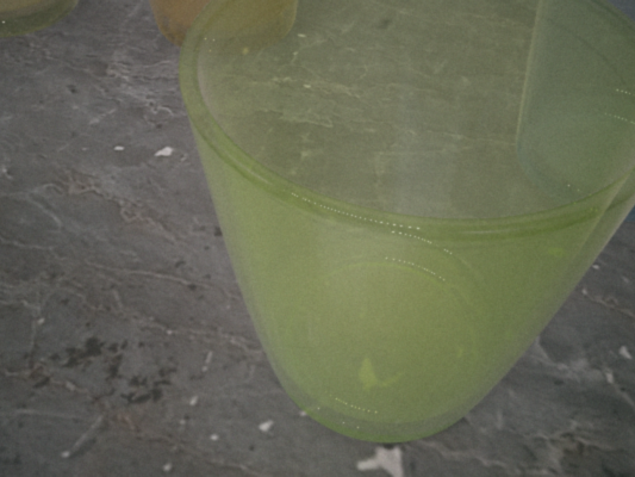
(1) Estimate depth: the green glass seen at (478,137). [cm] Round it. Format: JSON
Solution: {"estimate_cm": 16}
(2) Between the spot at (176,444) and the spot at (216,245), which is at greater depth? Format: JSON
Solution: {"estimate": "spot at (216,245)"}
(3) Based on this photo, what's the distance between the spot at (216,245) and the spot at (58,179) (cm)? Round it. Format: JSON
Solution: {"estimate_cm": 6}
(4) Camera distance of the spot at (58,179) (cm)? Round it. Format: JSON
Solution: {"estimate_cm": 22}
(5) Give the depth of the spot at (124,264) relative to the camera. [cm] Round it. Format: JSON
Solution: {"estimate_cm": 20}
(6) Compute the depth of the spot at (535,450) in camera coordinates. [cm] Round it. Format: JSON
Solution: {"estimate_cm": 16}
(7) Compute the norm of the vector from the spot at (17,264) to the green glass seen at (478,137). [cm] Round it. Format: JSON
Solution: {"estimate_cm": 14}
